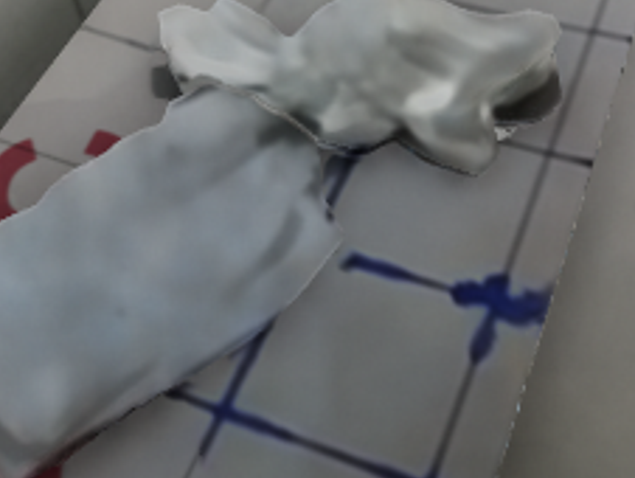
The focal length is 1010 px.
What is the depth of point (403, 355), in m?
0.147
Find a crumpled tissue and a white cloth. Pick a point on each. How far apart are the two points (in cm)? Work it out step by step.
Crumpled tissue: at (403, 77), depth ≈ 16.9 cm
White cloth: at (150, 271), depth ≈ 15.5 cm
Difference in the image plane ≈ 5.1 cm
Depth difference = 16.9 - 15.5 = 1.4 cm
Distance = √(difference in the image plane² + depth difference²) = √(5.1² + 1.4²) = 5.3 cm
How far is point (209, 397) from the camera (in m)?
0.146
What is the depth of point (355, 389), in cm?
14.5
